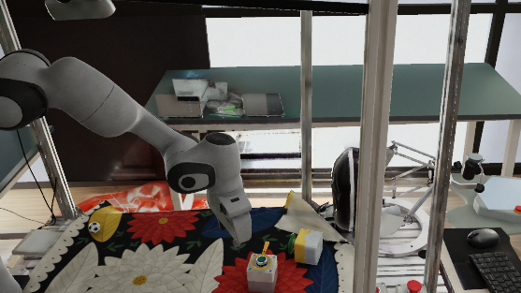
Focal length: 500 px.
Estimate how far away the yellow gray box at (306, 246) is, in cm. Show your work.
Actual span ~ 10.1 cm
Opposite edges: (288, 243), (322, 249)
Apparent span = sqrt((322 - 288)**2 + (249 - 243)**2) = 35 px
Distance from the camera = focal length * actual span / apparent span = 500 * 10.1 / 35 = 144.3 cm
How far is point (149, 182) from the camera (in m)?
3.15
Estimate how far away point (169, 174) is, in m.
1.14
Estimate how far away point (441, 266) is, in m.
1.43
